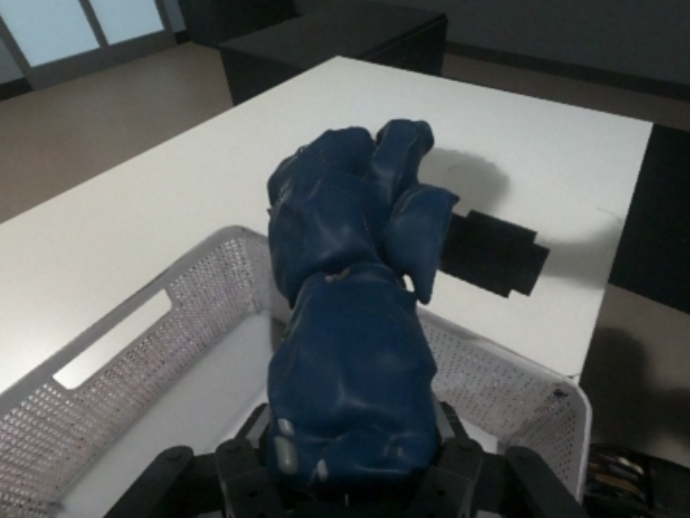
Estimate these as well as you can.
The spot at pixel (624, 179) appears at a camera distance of 63.4 cm.
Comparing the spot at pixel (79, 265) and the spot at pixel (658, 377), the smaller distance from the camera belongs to the spot at pixel (79, 265).
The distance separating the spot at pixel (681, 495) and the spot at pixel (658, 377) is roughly 88.2 cm.
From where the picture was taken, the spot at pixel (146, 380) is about 37.7 cm away.
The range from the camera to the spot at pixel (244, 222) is 59.7 cm.
